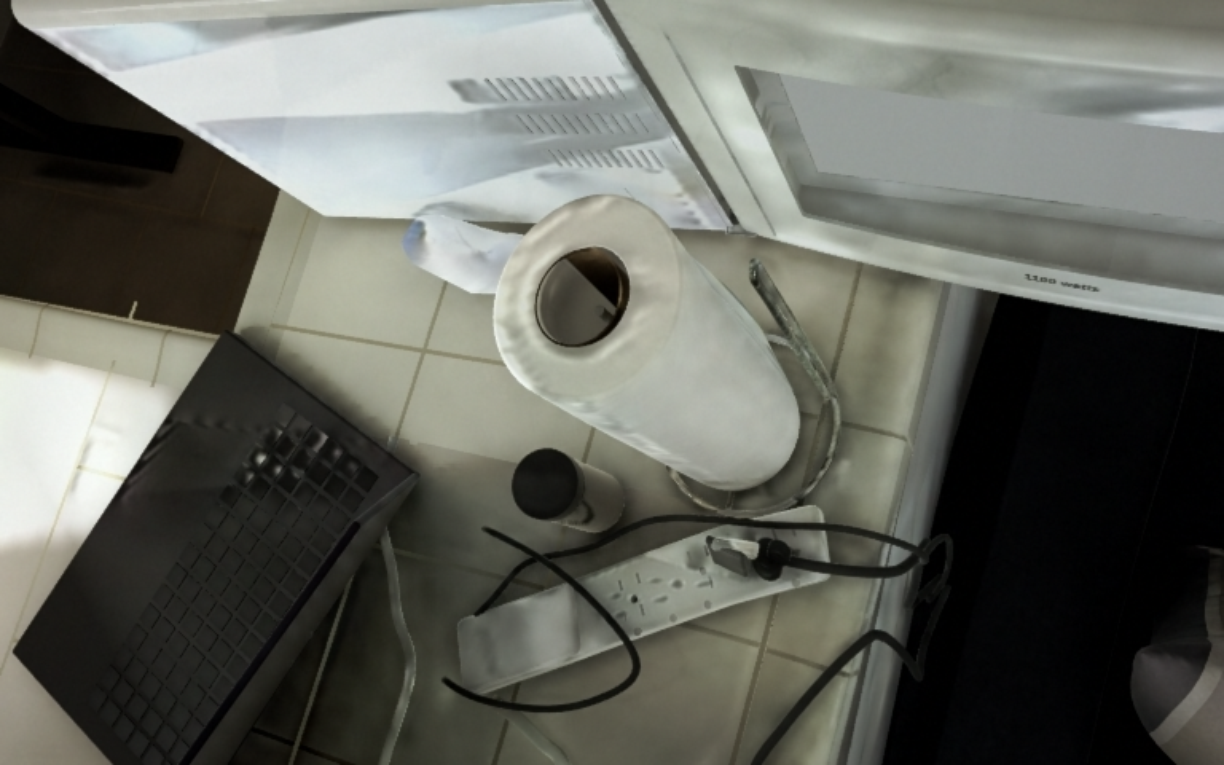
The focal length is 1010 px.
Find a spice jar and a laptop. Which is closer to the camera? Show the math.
Spice jar: pixel (547, 485), depth: about 62.1 cm
Laptop: pixel (156, 628), depth: about 78.3 cm
Compare the depths: 62.1 < 78.3
Answer: spice jar
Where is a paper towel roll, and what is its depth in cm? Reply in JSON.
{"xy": [627, 289], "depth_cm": 42.1}
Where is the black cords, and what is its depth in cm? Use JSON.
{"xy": [851, 529], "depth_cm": 60.2}
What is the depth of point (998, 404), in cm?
93.1
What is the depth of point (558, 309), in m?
0.448
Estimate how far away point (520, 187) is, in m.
0.688
